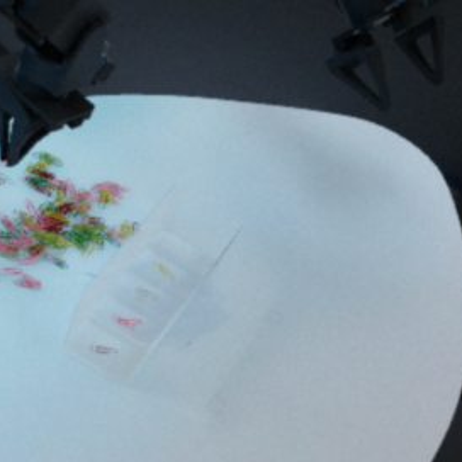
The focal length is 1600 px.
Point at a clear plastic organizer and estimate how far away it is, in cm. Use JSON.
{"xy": [206, 323], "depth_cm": 158.9}
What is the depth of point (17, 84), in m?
1.562
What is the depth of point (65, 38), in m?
1.489
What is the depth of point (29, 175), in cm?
174.7
